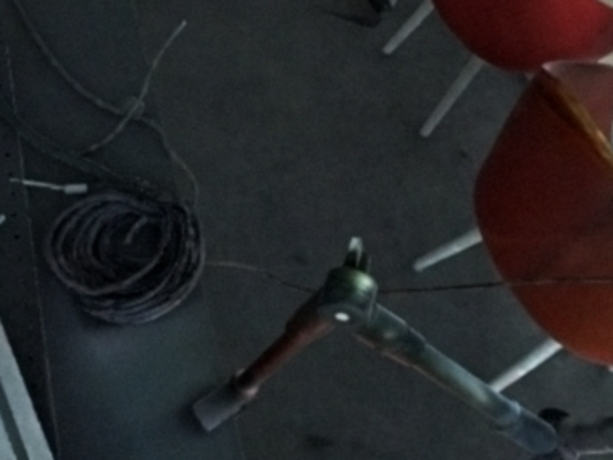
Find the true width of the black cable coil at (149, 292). Approx. 15.4 cm.
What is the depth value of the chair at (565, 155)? Approx. 96.8 cm.
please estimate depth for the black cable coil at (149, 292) Approx. 55.5 cm.
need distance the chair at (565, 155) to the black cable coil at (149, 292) Approx. 76.2 cm.
